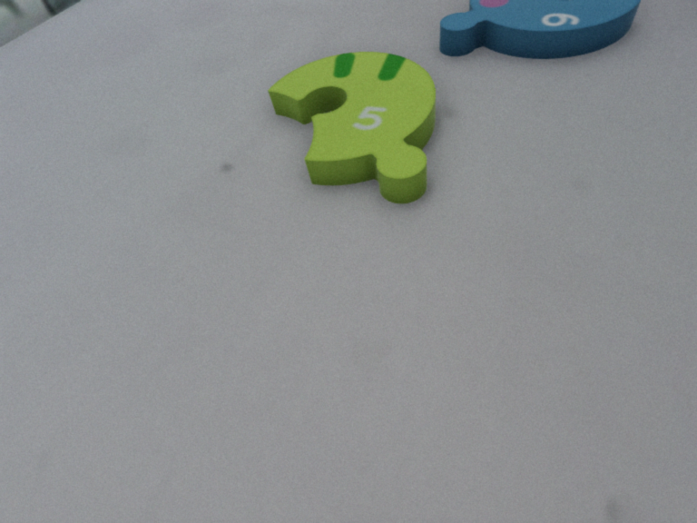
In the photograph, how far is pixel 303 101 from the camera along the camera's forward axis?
11.3cm

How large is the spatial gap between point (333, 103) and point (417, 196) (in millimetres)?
45

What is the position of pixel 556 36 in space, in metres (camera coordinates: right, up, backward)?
(0.058, 0.063, -0.114)

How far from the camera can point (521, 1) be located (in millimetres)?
125

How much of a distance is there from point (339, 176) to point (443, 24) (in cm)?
6.6

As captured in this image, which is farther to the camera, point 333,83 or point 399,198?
point 333,83

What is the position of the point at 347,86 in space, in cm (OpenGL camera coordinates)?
(0.0, 4.9, -11.3)

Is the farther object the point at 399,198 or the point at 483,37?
the point at 483,37

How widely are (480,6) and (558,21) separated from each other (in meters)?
0.03

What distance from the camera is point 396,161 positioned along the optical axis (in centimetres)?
9.2

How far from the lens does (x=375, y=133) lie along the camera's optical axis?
99 millimetres

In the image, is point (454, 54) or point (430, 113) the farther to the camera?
point (454, 54)

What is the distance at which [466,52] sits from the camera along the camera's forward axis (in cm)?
12.6

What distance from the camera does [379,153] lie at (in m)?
0.09

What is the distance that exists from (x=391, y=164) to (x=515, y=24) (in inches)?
2.62

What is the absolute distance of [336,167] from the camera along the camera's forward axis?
9.7 cm

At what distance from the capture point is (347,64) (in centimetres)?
12.0

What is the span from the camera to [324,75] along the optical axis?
0.12 metres

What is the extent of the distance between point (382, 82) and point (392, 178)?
38 millimetres

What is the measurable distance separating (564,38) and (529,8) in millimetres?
17

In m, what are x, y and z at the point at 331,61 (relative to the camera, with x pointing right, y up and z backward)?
(-0.005, 0.060, -0.122)
